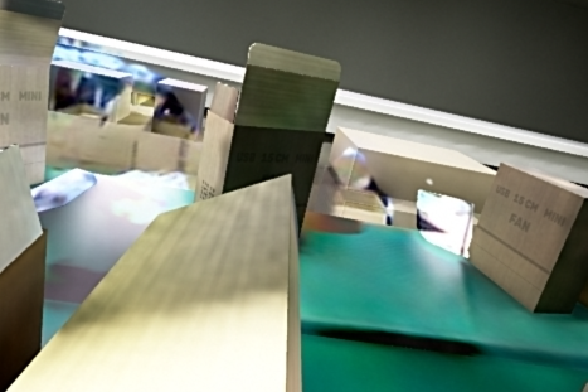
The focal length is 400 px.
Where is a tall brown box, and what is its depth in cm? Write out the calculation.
Position in the image: (558, 223)
Opposite edges: (516, 298), (563, 179)
Apparent size = √((563 - 516)² + (298 - 179)²) = 128 px
True size ≈ 24.5 cm
Depth = focal length × true size / apparent size = 400 × 24.5 / 128 = 76.6 cm
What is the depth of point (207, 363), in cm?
10.9
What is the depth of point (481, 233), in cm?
86.8
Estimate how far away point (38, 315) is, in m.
0.234
